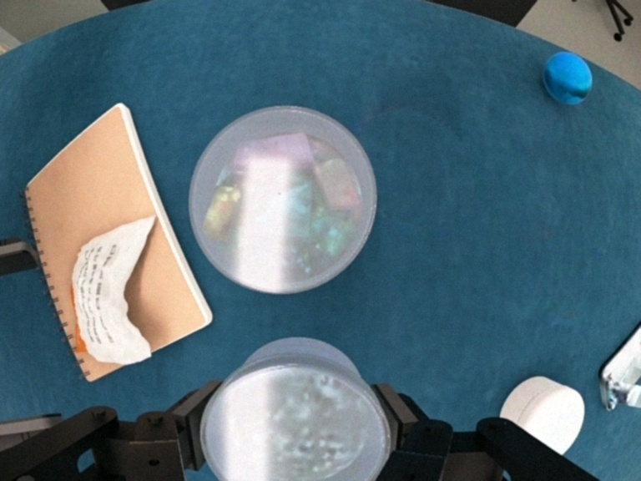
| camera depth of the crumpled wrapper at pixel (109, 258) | 7.8 inches |
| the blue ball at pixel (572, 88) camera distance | 7.8 inches |
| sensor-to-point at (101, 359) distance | 7.4 inches |
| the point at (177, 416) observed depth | 3.2 inches |
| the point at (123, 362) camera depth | 7.3 inches |
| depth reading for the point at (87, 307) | 7.0 inches |
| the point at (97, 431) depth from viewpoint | 2.4 inches |
